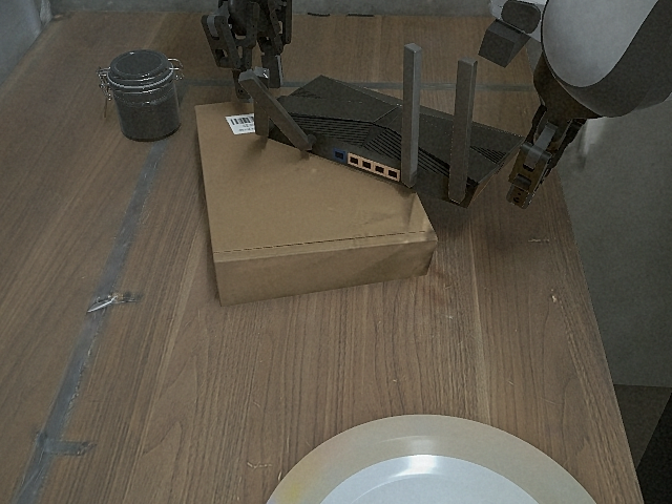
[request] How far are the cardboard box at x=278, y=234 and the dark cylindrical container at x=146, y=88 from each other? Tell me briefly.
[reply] Looks like 29.7 centimetres.
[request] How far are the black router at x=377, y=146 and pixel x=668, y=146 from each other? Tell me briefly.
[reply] Looks like 77.2 centimetres.
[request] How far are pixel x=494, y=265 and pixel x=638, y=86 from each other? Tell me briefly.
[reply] Looks like 36.5 centimetres.
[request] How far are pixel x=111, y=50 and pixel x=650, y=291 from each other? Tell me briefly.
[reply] Looks like 112.1 centimetres.
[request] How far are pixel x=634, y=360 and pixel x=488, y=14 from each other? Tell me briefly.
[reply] Looks like 88.6 centimetres.
